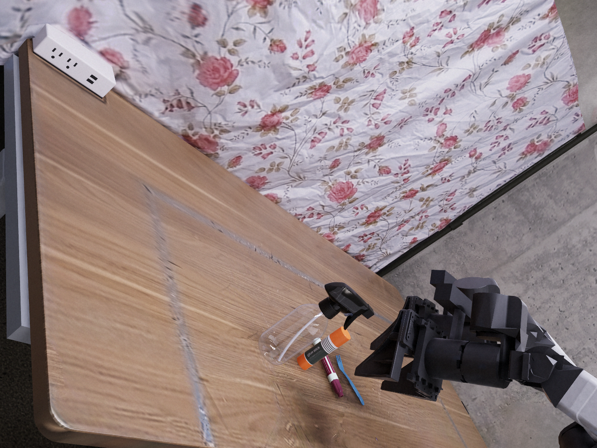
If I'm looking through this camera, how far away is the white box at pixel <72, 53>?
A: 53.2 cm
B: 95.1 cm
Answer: B: 95.1 cm
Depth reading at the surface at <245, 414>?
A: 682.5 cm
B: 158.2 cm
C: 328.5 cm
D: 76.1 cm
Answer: D: 76.1 cm
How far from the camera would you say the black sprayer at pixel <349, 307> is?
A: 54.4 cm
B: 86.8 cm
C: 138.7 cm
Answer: B: 86.8 cm
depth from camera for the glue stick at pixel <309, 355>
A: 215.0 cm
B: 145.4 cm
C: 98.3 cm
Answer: C: 98.3 cm
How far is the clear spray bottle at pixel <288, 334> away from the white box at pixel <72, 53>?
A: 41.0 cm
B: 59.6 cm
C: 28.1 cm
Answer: B: 59.6 cm
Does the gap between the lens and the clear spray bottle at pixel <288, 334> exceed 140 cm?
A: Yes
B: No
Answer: B: No
